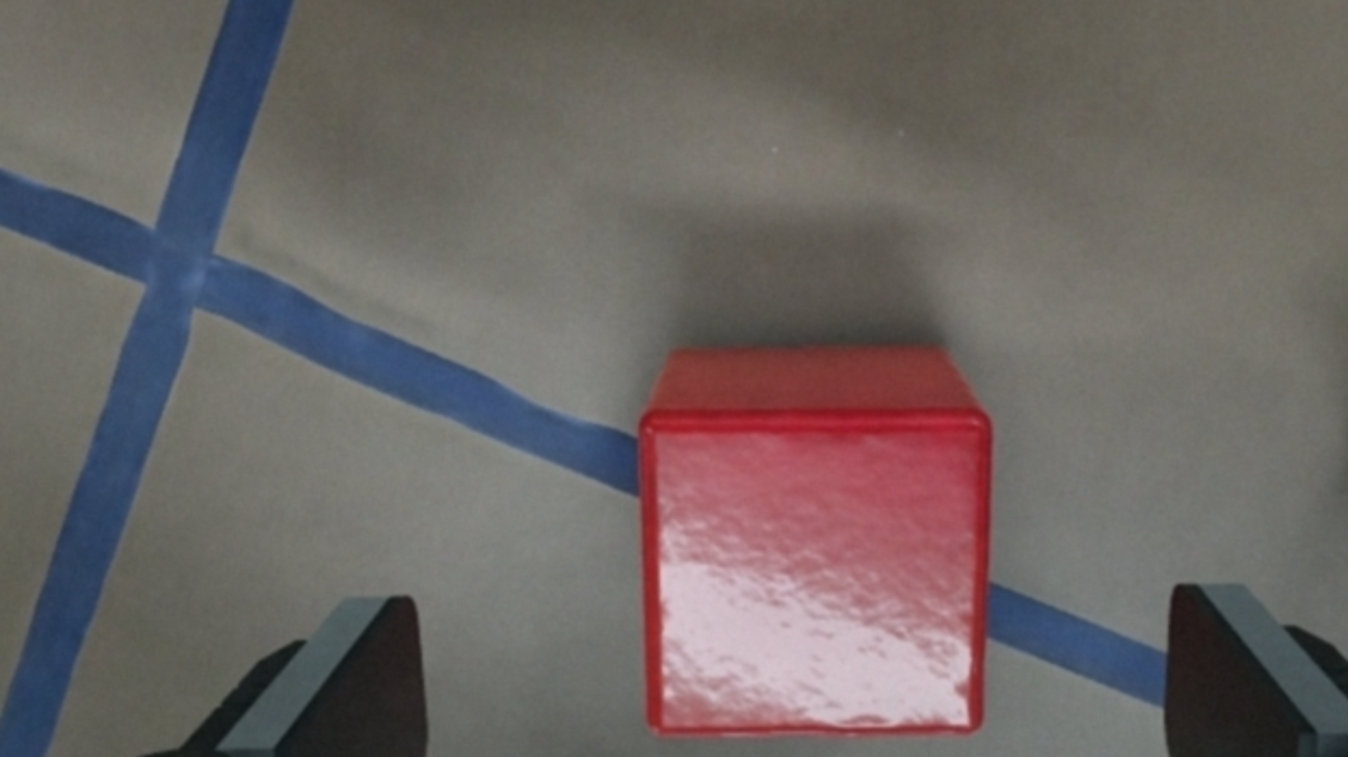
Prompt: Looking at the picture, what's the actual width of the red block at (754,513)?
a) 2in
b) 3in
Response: a

